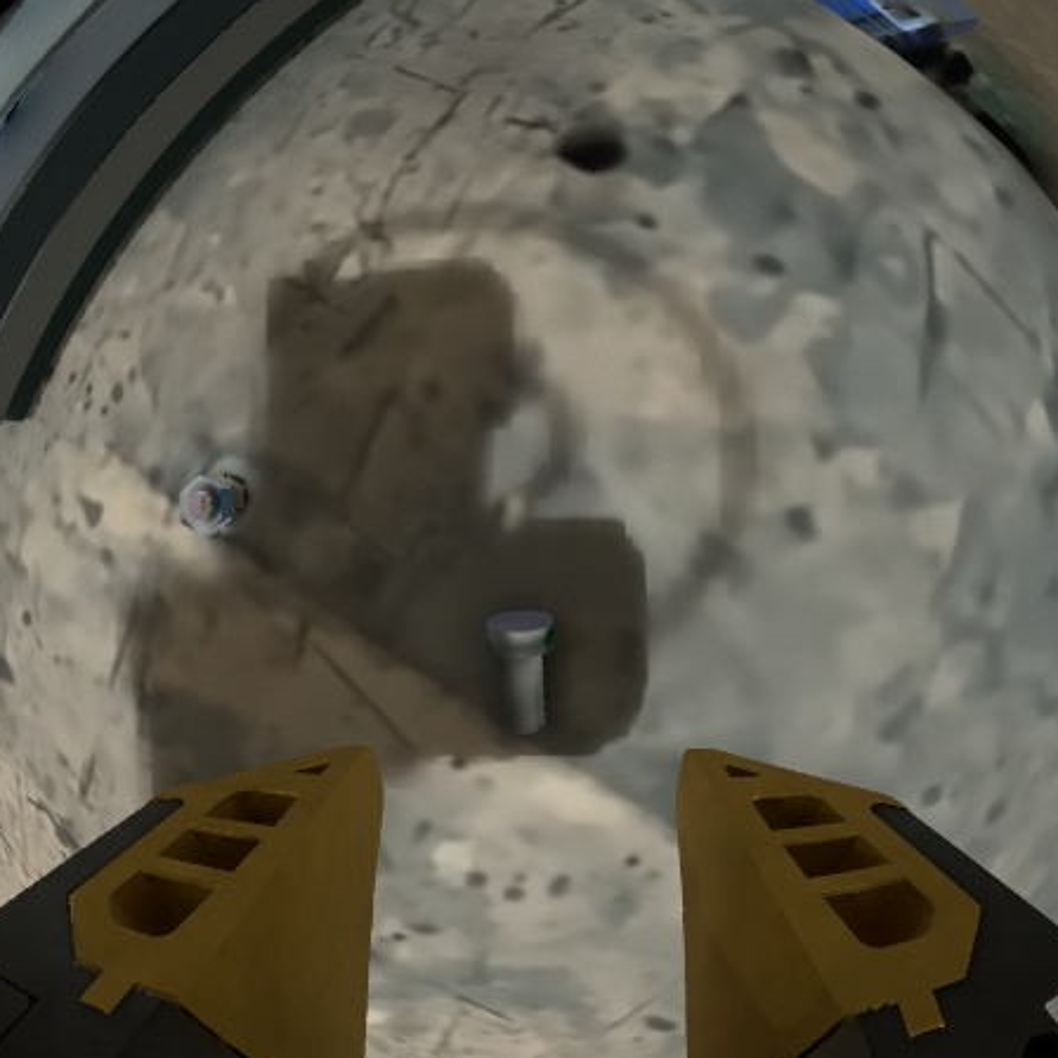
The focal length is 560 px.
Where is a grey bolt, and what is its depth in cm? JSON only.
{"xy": [527, 641], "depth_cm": 13.9}
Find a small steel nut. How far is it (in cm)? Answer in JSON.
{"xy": [213, 490], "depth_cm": 14.3}
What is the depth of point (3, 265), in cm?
8.7
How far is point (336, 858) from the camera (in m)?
0.068
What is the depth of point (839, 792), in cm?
6.7
